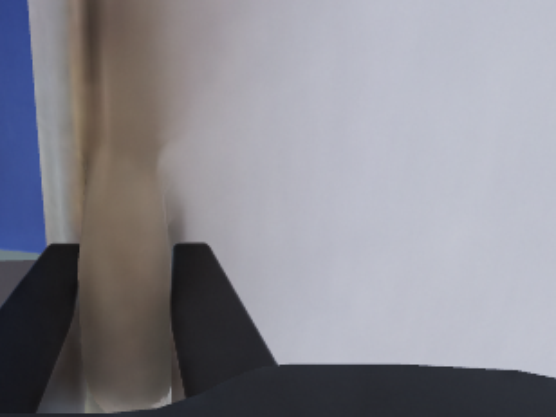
The range from the camera to the point at [522, 345] is 8.1 inches.
The distance from the camera to the point at [511, 315] is 7.8 inches.
Looking through the camera, the point at [17, 222] is about 13.3 inches away.
Measured from the camera, the point at [80, 278] is 4.8 inches away.
The 3D distance between the point at [273, 318] and the point at [44, 358] comes to 2.2 inches.
Measured from the camera, the farther of the point at [44, 358] and the point at [354, 233] is the point at [354, 233].
The point at [273, 318] appears at a camera distance of 6.5 inches.
